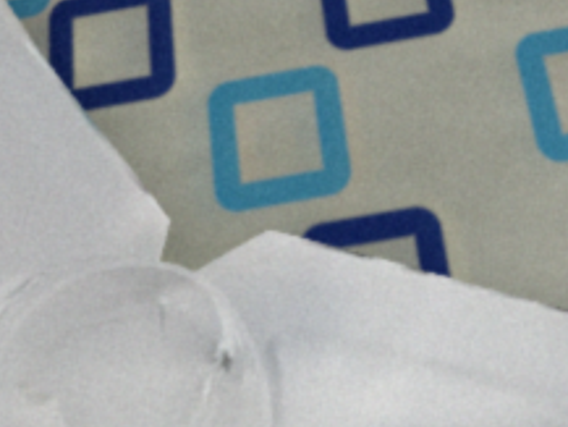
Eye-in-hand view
(1) Give the depth of the point at (354, 132) relative to the camera.
(1) 44 centimeters
(2) 93 centimeters
Solution: 1
(2) Please tell me the depth of the point at (121, 79) as seen from the camera.
(1) 23 centimeters
(2) 95 centimeters
(3) 47 centimeters
Solution: 3
(3) How far apart are the point at (354, 132) and the point at (514, 208) in real space, point to point?
(1) 4 centimeters
(2) 6 centimeters
Solution: 2
(4) Check whether the distance from the camera to the point at (19, 176) exceeds 65 centimeters.
(1) No
(2) Yes
Solution: 1
